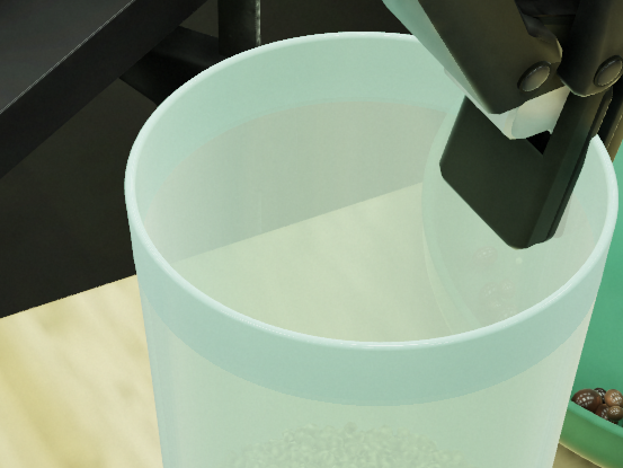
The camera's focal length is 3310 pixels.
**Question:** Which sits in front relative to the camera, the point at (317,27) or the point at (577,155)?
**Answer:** the point at (577,155)

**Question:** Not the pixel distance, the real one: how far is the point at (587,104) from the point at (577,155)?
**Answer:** 13 mm

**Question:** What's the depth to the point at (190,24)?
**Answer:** 2185 mm

